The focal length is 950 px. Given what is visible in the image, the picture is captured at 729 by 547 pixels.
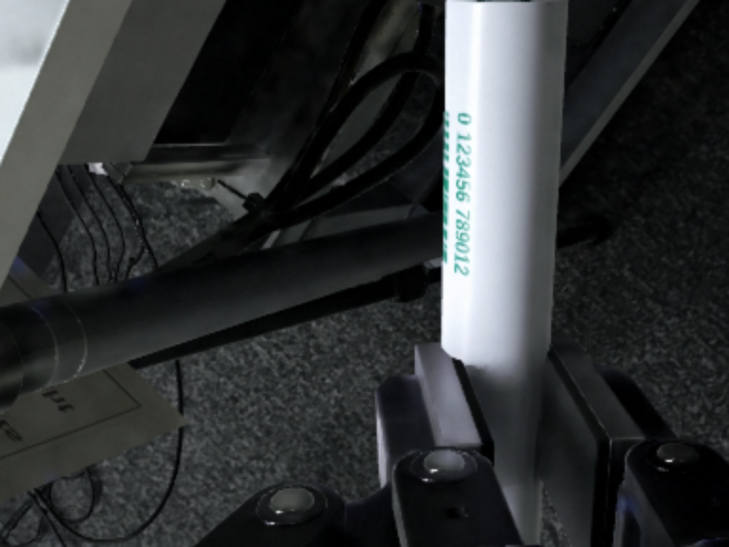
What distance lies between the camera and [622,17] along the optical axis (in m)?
0.843

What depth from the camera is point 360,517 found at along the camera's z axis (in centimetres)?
11.2

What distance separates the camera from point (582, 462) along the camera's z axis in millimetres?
128

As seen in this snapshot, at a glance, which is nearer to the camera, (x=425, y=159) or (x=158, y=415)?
(x=158, y=415)

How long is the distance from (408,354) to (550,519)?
23.3 cm

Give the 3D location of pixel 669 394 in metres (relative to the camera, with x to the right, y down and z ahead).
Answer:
(0.297, 0.118, 0.919)

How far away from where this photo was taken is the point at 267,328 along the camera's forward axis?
2.263 feet

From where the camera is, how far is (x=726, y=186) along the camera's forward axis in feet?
2.850

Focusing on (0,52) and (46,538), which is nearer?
(0,52)

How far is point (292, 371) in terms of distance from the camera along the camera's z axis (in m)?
1.132

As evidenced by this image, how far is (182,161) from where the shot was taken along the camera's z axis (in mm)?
676

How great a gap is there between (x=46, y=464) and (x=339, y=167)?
0.309 meters

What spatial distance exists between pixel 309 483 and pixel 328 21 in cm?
65.7

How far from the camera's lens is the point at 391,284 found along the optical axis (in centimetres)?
76.1

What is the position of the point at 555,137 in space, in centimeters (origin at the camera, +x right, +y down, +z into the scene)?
(2.7, -1.9, 13.4)

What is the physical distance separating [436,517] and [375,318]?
0.965 m

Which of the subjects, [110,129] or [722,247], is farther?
[722,247]
